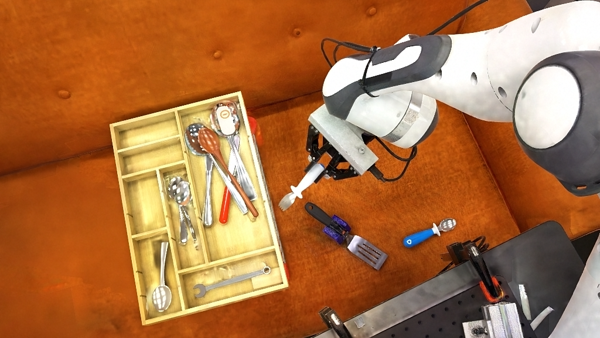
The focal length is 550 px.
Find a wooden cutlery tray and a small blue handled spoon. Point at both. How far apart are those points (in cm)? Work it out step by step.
Wooden cutlery tray: pixel (152, 208), depth ≈ 119.2 cm
Small blue handled spoon: pixel (424, 235), depth ≈ 125.5 cm
Offset across the image ≈ 61.2 cm
Depth offset = 125.5 - 119.2 = 6.3 cm
Total distance = sqrt(offset across the image^2 + depth offset^2) = sqrt(61.2^2 + 6.3^2) = 61.5 cm
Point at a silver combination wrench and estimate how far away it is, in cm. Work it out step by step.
Pixel: (221, 284)
Opposite edges: (200, 290), (271, 272)
Span in pixels = sqrt((271 - 200)^2 + (290 - 272)^2) = 73 px
Real span ≈ 15.2 cm
Depth = focal length * real span / span in pixels = 550 * 15.2 / 73 = 114.5 cm
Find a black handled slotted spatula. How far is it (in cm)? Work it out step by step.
Pixel: (341, 227)
Opposite edges: (304, 208), (384, 261)
Span in pixels = sqrt((384 - 304)^2 + (261 - 208)^2) = 96 px
Real span ≈ 22.3 cm
Depth = focal length * real span / span in pixels = 550 * 22.3 / 96 = 127.8 cm
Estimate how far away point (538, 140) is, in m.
0.449
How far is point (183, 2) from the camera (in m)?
1.088
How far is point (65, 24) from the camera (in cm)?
107.5
